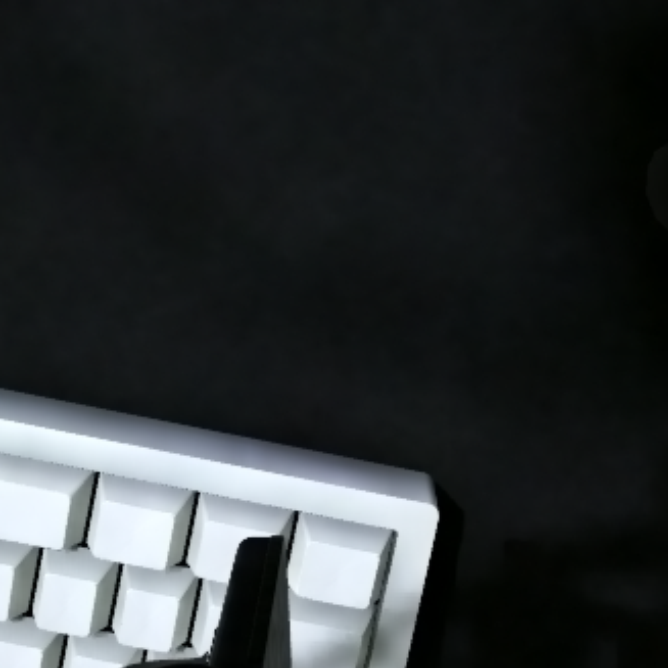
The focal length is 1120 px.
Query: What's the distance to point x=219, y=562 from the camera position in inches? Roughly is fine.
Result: 10 inches
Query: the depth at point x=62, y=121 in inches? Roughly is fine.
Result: 10 inches
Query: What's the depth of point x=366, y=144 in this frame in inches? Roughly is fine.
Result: 10 inches
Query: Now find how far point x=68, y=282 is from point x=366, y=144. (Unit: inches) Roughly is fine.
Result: 3 inches
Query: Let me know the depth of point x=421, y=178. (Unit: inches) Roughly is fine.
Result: 10 inches
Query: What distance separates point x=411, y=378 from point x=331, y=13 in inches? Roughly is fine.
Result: 4 inches
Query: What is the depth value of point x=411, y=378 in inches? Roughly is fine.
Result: 11 inches
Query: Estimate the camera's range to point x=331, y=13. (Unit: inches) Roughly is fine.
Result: 10 inches
